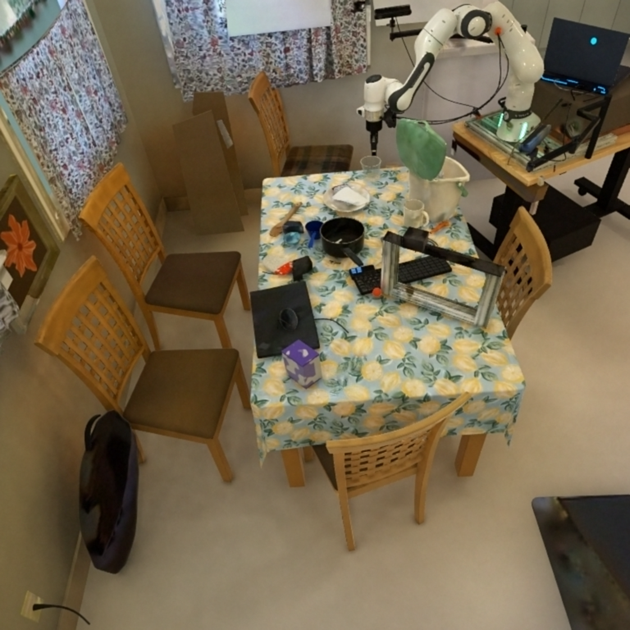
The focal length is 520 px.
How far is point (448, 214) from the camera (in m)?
2.260
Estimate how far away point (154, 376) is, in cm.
219.1
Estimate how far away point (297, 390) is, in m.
1.735
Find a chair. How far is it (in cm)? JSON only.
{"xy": [206, 386], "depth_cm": 212.8}
